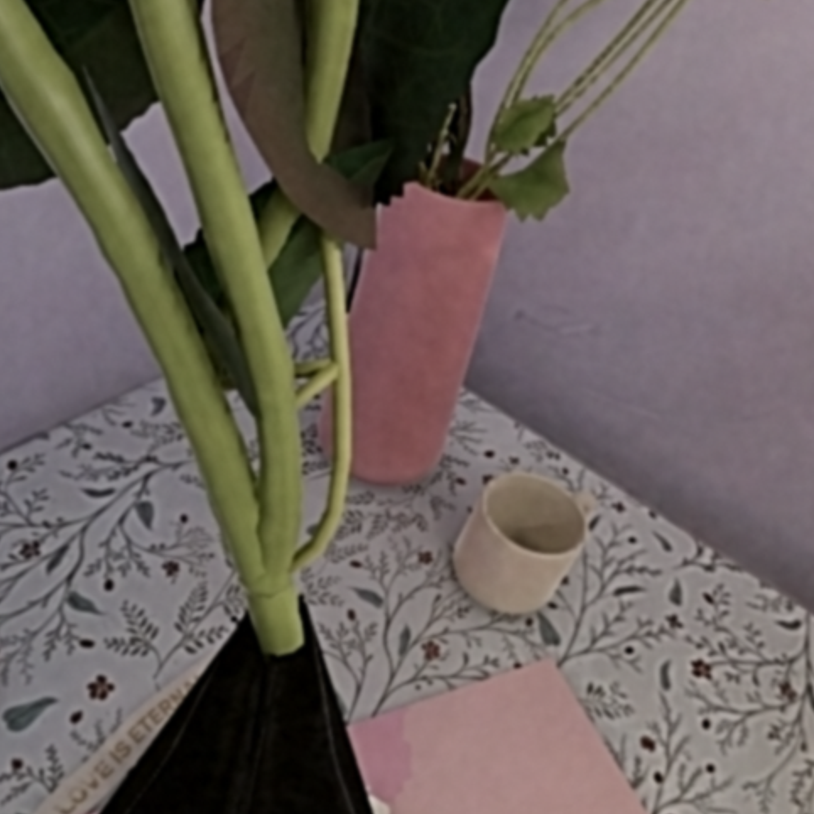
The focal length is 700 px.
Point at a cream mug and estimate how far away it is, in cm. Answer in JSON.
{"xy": [509, 546], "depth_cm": 53.5}
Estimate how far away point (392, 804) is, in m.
0.463
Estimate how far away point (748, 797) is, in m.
0.524
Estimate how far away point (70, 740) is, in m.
0.454
